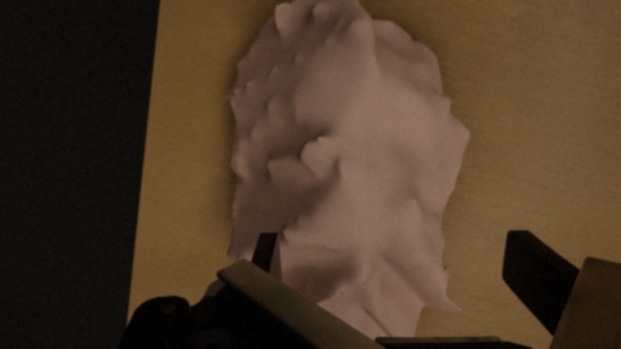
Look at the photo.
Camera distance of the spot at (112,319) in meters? 1.59 meters
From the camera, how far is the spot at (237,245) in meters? 0.31 meters
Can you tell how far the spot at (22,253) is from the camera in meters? 1.51 meters
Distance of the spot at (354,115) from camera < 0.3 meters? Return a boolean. true
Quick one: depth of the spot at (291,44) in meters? 0.26 meters
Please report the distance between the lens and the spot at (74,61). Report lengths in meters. 1.29 meters
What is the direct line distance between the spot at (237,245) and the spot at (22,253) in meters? 1.60 meters
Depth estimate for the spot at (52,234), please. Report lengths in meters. 1.48 meters
